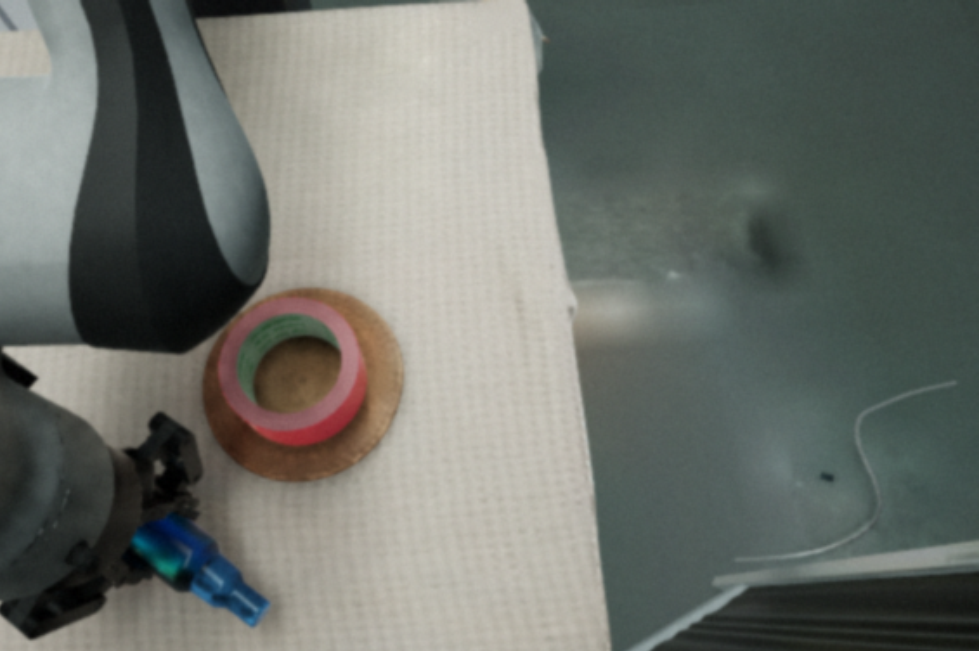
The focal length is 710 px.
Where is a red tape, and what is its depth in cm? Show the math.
Location: (234, 357)
Edges: (242, 318), (348, 424)
Size in the image = sqrt((348 - 242)^2 + (424 - 318)^2) = 150 px
Actual size: about 11.0 cm
Distance from the camera = focal length * actual size / size in the image = 710 * 11.0 / 150 = 52.1 cm
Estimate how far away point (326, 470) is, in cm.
52.5
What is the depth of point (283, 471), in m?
0.53
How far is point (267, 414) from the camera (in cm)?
49.3
